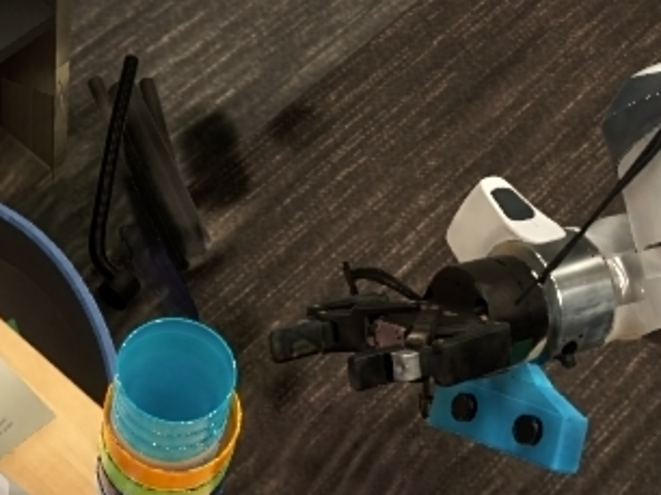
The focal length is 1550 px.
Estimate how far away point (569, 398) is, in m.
2.48
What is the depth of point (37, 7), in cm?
223.7
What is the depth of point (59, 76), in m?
2.37
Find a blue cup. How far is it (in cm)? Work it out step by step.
Position in the image: (167, 388)
Edge pixels: (115, 377), (235, 377)
Size in the image = 235 - 115 = 120 px
Real size ≈ 7.5 cm
Depth = focal length * real size / size in the image = 1550 * 7.5 / 120 = 96.9 cm
